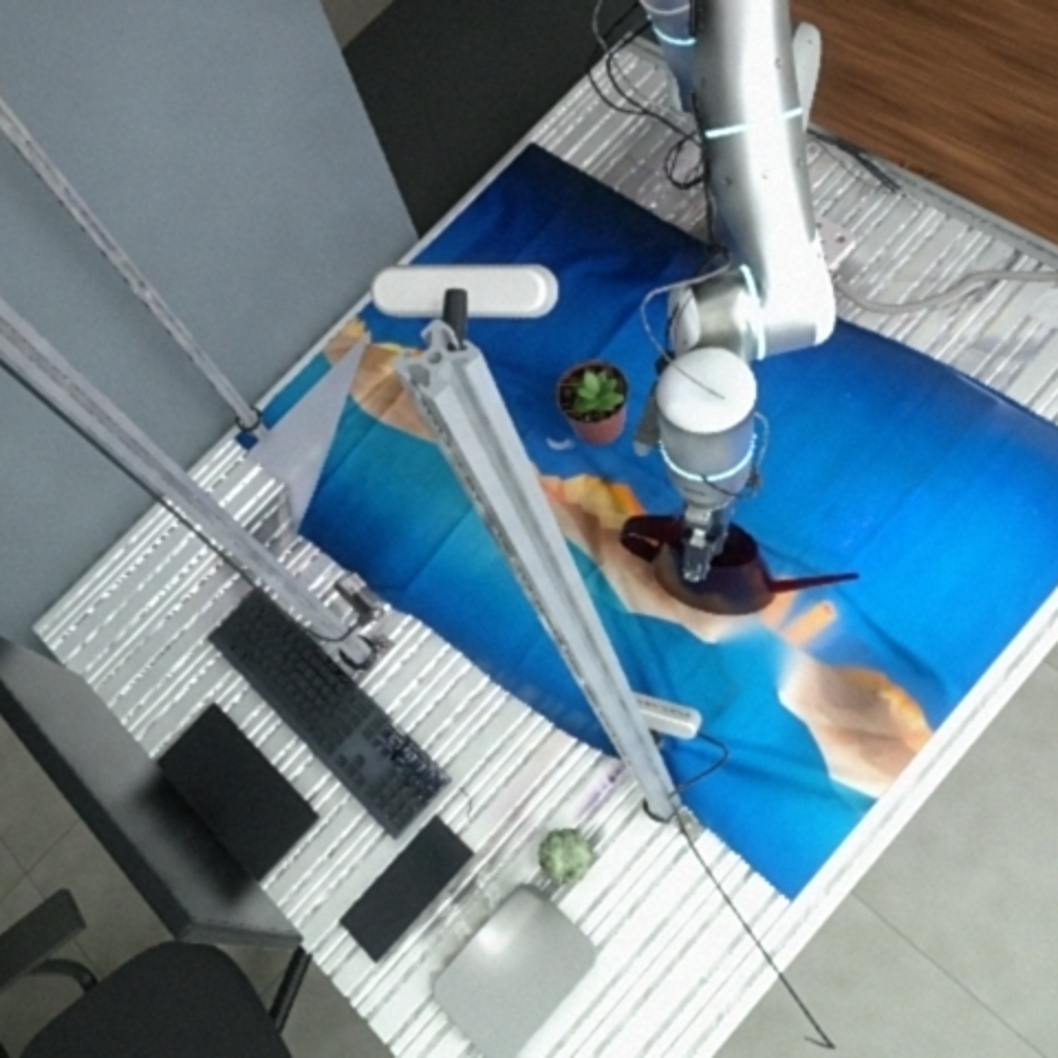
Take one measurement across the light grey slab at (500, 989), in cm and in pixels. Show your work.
True size ≈ 19.9 cm
Edge pixels: (463, 1032), (566, 915)
Size in pixels = √((566 − 463)² + (1032 − 915)²) = 156 px
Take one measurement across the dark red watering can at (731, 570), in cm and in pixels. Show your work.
True size ≈ 12.7 cm
Edge pixels: (714, 614), (747, 533)
Size in pixels = √((747 − 714)² + (614 − 533)²) = 87 px
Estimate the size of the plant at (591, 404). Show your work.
True size ≈ 13.0 cm
Edge pixels: (591, 359), (591, 444)
Size in pixels = 444 − 359 = 85 px
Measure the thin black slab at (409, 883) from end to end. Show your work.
True size ≈ 19.9 cm
Edge pixels: (357, 942), (455, 833)
Size in pixels = √((455 − 357)² + (942 − 833)²) = 147 px
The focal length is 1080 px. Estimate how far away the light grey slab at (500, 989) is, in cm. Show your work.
Depth = focal length × true size / size in pixels = 1080 × 19.9 / 156 = 137.8 cm
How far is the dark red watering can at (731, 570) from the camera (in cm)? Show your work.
Depth = focal length × true size / size in pixels = 1080 × 12.7 / 87 = 157.7 cm
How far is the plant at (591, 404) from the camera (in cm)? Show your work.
Depth = focal length × true size / size in pixels = 1080 × 13.0 / 85 = 165.2 cm
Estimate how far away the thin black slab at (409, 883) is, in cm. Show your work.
Depth = focal length × true size / size in pixels = 1080 × 19.9 / 147 = 146.2 cm
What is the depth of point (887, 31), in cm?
200.7
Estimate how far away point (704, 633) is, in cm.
154.8
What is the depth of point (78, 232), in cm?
145.7
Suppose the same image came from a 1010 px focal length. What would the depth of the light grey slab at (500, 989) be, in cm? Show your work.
Depth = focal length × true size / size in pixels = 1010 × 19.9 / 156 = 128.8 cm
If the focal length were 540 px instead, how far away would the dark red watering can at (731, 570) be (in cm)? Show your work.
Depth = focal length × true size / size in pixels = 540 × 12.7 / 87 = 78.8 cm
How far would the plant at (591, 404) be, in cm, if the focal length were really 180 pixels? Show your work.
Depth = focal length × true size / size in pixels = 180 × 13.0 / 85 = 27.5 cm
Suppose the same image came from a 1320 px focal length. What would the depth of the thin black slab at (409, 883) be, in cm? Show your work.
Depth = focal length × true size / size in pixels = 1320 × 19.9 / 147 = 178.7 cm
